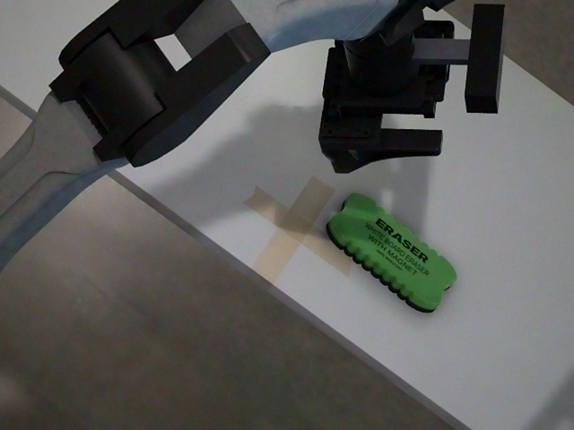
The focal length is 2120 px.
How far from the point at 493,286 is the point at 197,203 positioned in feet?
0.979

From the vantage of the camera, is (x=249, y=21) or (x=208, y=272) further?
(x=208, y=272)

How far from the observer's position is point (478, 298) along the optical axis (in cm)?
197.8

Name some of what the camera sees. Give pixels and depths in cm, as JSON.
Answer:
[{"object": "green eraser", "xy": [357, 223], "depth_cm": 194.0}]

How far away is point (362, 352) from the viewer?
1905 mm

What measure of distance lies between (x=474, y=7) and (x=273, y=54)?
34.0 cm

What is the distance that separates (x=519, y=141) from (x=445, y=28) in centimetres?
33.7

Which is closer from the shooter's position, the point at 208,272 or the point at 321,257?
the point at 321,257

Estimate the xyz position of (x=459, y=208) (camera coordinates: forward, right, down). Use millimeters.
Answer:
(2019, 165, -6)

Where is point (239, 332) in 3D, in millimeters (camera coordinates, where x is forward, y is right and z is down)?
(2740, -62, 153)

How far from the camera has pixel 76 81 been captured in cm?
143.3

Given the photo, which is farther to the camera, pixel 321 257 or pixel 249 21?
pixel 321 257

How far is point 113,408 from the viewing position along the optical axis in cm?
261.9

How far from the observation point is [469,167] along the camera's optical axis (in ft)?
6.716

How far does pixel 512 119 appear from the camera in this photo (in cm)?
209.6

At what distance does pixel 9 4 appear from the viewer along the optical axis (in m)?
1.926

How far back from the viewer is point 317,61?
2.035 meters

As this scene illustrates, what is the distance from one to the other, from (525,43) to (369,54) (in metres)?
1.526
